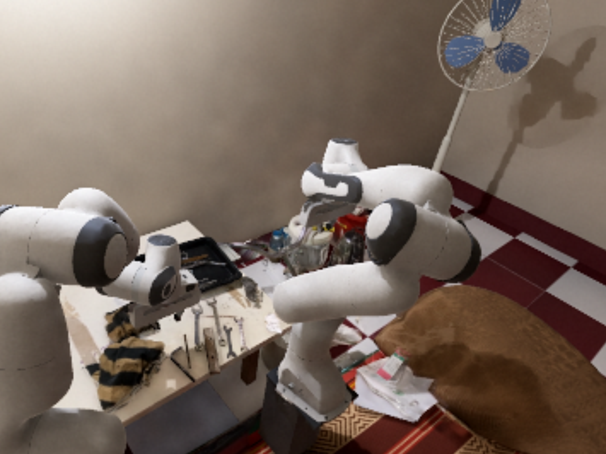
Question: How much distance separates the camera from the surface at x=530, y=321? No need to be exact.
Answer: 2.0 m

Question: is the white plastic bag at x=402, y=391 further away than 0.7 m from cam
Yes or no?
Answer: yes

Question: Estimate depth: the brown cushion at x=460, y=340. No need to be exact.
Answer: 1.8 m

